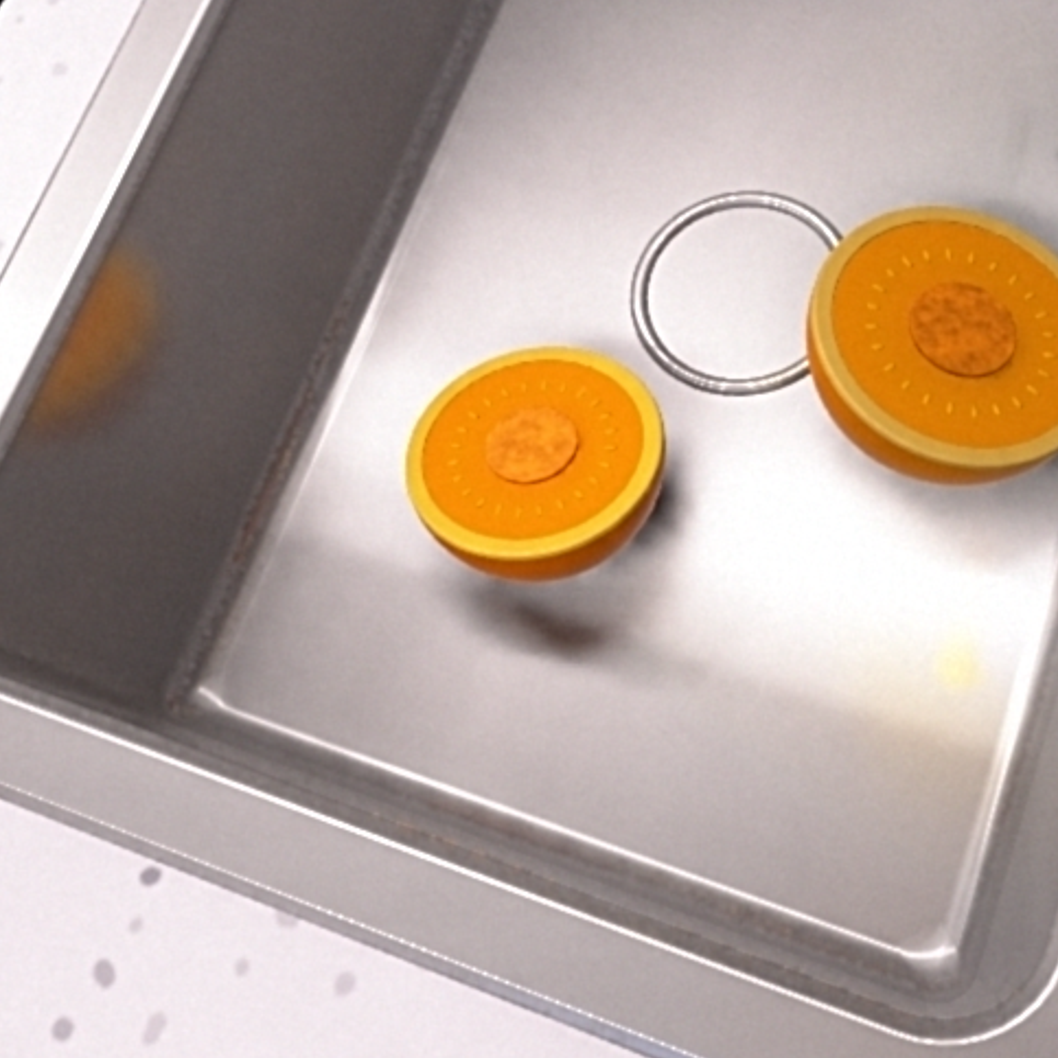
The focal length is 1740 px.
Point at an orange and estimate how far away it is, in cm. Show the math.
Position in the image: (491, 458)
Opposite edges: (405, 464), (665, 464)
Size in the image = 665 - 405 = 260 px
Real size ≈ 4.2 cm
Depth = focal length * real size / size in the image = 1740 * 4.2 / 260 = 28.1 cm
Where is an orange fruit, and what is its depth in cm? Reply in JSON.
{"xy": [934, 364], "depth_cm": 26.5}
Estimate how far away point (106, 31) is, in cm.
27.0
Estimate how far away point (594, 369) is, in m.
0.29
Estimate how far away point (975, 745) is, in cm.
26.7
